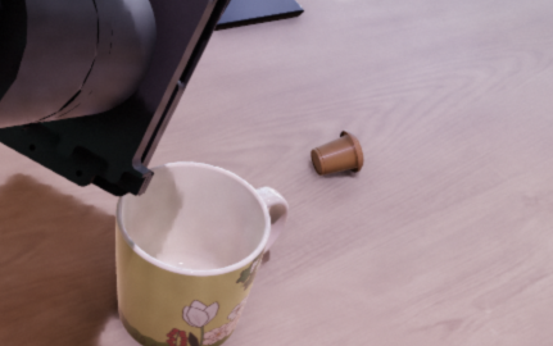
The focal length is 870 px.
Query: Is the brown coffee capsule at pixel (329, 154) more remote from the camera than the floral coffee cup at pixel (214, 219)? (yes/no)
Result: Yes.
Query: what's the gap in depth from pixel (121, 201) to pixel (27, 212)
Give it in metres.
Result: 0.090m.
Query: What's the z-distance of pixel (259, 291) from the camera (metres)?
Result: About 0.532m from the camera.
Query: Would pixel (382, 94) be farther from the viewpoint than pixel (36, 28)? (yes/no)
Result: Yes.
Query: Is the gap between the camera and pixel (524, 123) smaller than 0.95m? (yes/no)
Result: Yes.
Query: If I drew a straight line from pixel (36, 28) to the floral coffee cup at pixel (214, 219), how long would it be (metres)?
Result: Estimated: 0.304m.
Query: What's the camera's distance to pixel (365, 100) (metres)?
Result: I'd say 0.698m.
